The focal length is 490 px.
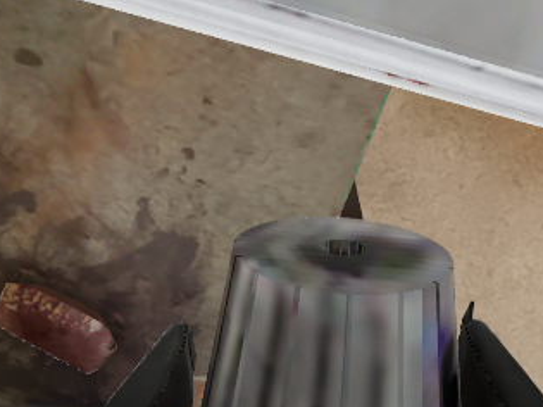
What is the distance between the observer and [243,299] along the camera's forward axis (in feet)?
0.25

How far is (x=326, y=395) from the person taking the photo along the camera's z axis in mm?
70

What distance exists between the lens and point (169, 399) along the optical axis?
91 millimetres

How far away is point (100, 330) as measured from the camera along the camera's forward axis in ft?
1.61

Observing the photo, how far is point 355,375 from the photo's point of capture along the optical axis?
69 millimetres

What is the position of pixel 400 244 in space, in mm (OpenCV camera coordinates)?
(24, 6, 88)

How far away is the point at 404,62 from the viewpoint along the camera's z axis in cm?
15.5

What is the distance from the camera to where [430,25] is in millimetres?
135

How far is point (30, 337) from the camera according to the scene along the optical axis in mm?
506
